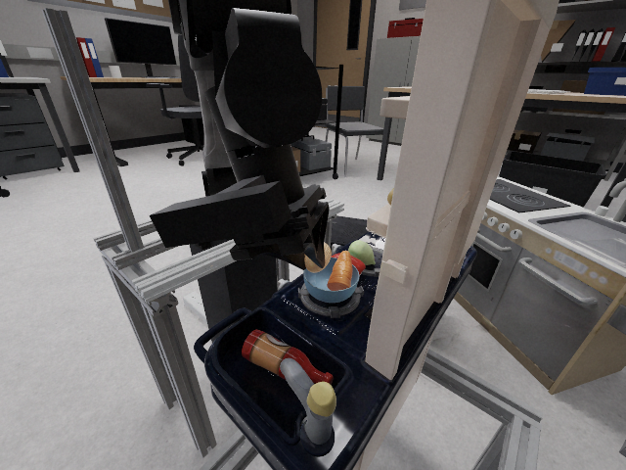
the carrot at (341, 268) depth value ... 14.0 inches
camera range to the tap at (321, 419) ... 8.0 inches
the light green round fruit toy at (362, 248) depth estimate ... 16.2 inches
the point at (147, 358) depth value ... 25.3 inches
